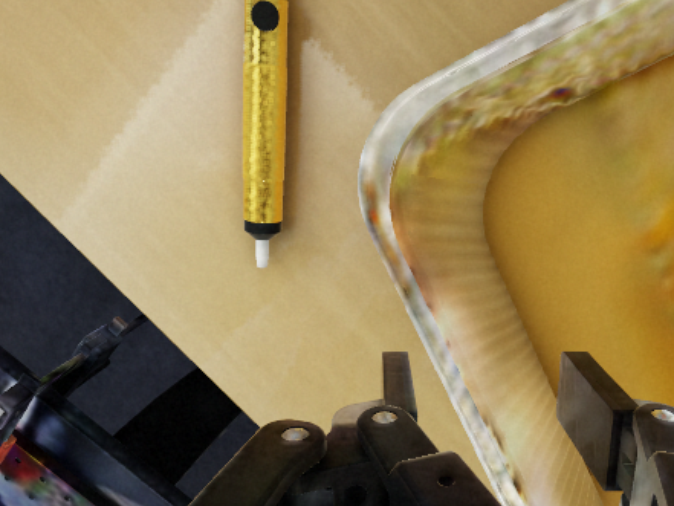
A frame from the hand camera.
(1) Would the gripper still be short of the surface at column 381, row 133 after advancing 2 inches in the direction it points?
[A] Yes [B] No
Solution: A
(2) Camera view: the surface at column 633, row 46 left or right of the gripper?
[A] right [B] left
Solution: A
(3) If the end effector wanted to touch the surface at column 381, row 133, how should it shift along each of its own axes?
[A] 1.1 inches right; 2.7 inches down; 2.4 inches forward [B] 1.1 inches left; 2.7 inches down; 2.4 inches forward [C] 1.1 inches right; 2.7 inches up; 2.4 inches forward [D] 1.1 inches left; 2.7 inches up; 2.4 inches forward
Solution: D
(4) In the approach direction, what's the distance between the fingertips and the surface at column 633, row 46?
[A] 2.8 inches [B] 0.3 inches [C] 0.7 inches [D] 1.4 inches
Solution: A
